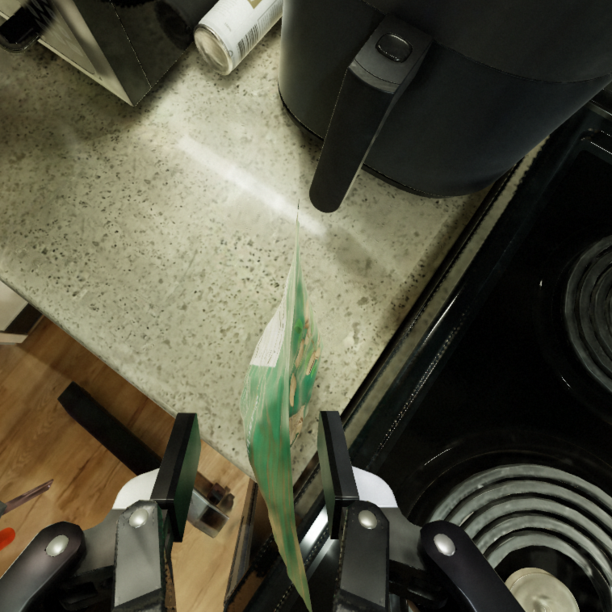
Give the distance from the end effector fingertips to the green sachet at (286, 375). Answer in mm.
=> 23
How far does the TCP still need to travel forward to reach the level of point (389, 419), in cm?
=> 9
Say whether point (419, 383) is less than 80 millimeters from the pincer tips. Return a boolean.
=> False
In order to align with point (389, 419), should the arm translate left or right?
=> right
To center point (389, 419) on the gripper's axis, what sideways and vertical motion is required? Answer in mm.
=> right: 97, down: 86
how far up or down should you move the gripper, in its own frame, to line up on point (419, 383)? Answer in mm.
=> down: 65
